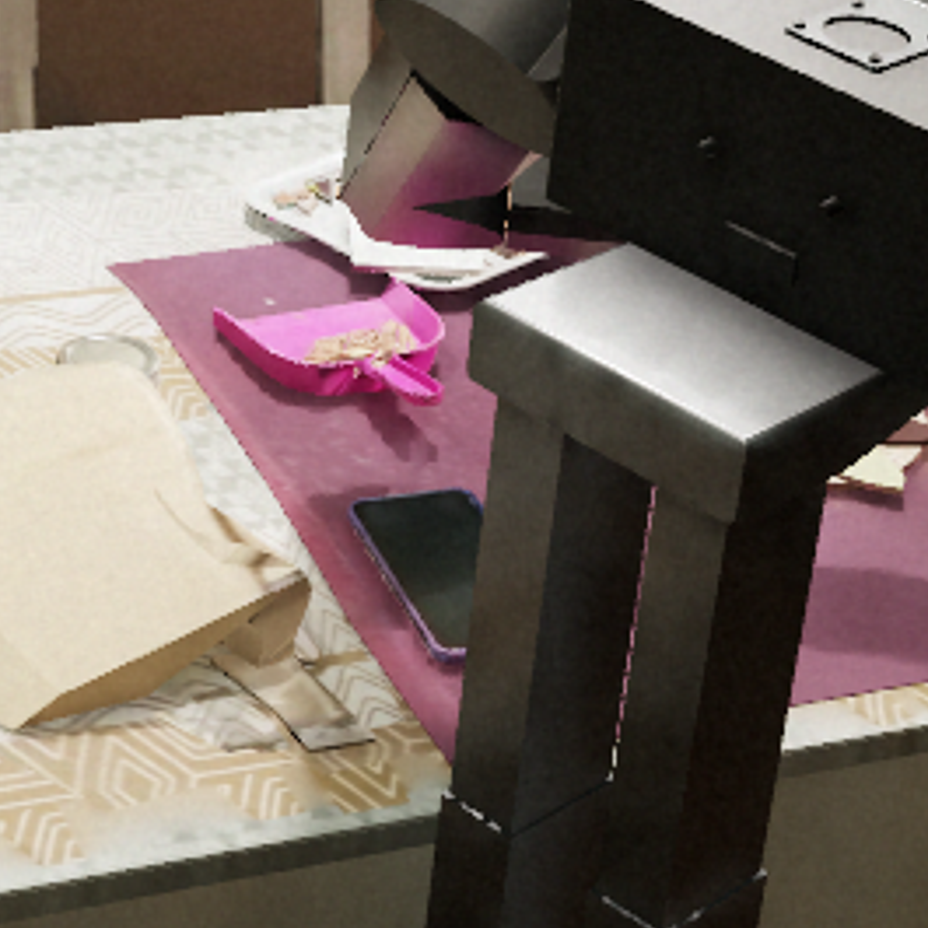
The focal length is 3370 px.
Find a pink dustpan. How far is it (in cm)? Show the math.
Pixel: (411, 379)
Opposite edges: (231, 343), (437, 343)
Span in the image = 437 - 231 = 206 px
Physical span ≈ 13.5 cm
Distance = focal length × physical span / span in the image = 3370 × 13.5 / 206 = 220.8 cm
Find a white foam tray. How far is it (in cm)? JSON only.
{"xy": [260, 194], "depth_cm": 234.3}
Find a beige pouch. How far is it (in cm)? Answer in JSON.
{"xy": [106, 569], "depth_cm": 184.0}
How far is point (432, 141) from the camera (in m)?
1.734
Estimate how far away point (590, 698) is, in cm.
157.5
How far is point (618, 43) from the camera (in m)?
1.506
